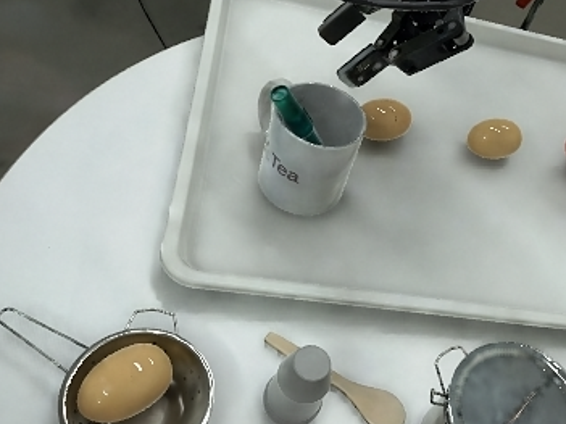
(1) quick q: the spot at pixel x=345, y=79 under 300 mm from the cam?
Solution: no
(2) How far off is the spot at pixel x=187, y=213 from whoever took this picture?
Solution: 563 mm
(3) distance from camera to the white printed mug at pixel x=300, y=174?
Solution: 558 mm
(4) How far is the egg at pixel x=481, y=141 from me, looking through this camera?
Solution: 668 mm
(5) What distance separates the spot at pixel x=313, y=191 from the camera?
Solution: 574 mm
(6) What's the distance to the spot at pixel x=366, y=244 from the camera position?
Solution: 597 mm
(7) Guess how far the spot at pixel x=189, y=386 is from the lens.
Solution: 482 mm
(8) Could you estimate how far the spot at pixel x=171, y=182 is from the camera?
Solution: 608 mm
